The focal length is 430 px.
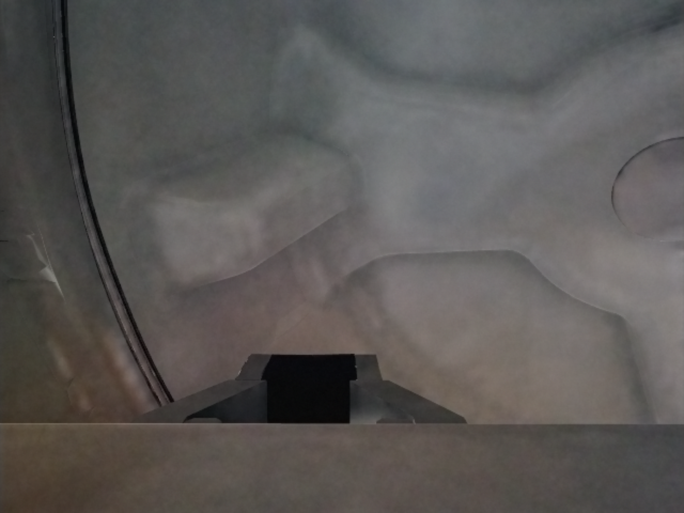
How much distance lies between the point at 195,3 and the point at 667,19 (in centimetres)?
11.0

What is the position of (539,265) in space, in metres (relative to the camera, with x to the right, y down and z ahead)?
(0.059, 0.003, 0.126)

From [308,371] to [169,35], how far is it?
0.248 feet

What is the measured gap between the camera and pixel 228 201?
96 millimetres

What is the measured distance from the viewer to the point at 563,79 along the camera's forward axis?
110 mm

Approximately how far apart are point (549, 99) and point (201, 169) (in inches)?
3.56

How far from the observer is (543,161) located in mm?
113

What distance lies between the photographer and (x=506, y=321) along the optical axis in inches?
6.09

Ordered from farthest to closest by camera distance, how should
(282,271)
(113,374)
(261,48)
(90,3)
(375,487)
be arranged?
(282,271)
(261,48)
(113,374)
(90,3)
(375,487)

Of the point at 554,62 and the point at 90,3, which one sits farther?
the point at 554,62

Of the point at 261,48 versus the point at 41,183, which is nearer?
the point at 41,183

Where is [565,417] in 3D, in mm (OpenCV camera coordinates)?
(85, 61, 161)

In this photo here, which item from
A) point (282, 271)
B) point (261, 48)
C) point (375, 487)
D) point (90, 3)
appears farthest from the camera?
point (282, 271)

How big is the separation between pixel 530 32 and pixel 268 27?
7.2cm

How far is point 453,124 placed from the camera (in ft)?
0.388

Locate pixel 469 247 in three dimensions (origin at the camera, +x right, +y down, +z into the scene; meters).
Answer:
(0.040, -0.003, 0.132)

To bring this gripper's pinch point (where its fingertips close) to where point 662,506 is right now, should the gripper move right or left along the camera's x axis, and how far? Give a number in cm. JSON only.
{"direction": "right", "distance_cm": 3.3}

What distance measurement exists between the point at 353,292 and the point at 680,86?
120mm

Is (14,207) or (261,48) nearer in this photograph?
(14,207)

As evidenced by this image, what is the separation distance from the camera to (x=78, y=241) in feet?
0.279

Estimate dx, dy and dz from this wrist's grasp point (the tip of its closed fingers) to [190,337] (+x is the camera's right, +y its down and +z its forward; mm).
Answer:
(-34, -9, 11)

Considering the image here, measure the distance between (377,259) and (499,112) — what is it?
0.231ft

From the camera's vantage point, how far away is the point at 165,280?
103mm

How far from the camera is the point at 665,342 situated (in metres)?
0.119

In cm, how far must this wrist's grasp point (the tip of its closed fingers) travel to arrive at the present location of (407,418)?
4.0

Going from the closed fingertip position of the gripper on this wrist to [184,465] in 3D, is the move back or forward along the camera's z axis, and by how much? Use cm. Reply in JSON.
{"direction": "back", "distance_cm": 6.2}

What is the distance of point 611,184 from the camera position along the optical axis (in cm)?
10.9
